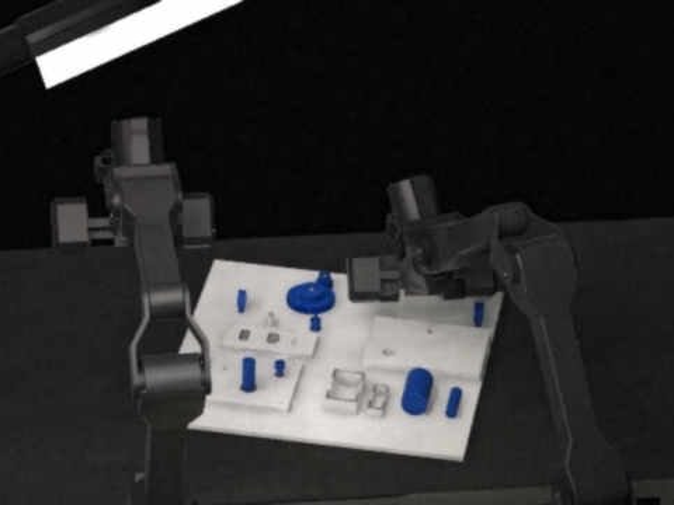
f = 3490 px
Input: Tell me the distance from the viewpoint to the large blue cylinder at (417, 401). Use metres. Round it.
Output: about 4.3 meters
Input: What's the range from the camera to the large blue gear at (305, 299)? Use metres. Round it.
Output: about 4.5 meters
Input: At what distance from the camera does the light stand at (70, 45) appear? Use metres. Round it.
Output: about 3.7 meters
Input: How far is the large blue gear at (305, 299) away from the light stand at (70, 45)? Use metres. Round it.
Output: about 0.8 meters
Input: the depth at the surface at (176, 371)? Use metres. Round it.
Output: about 3.7 meters
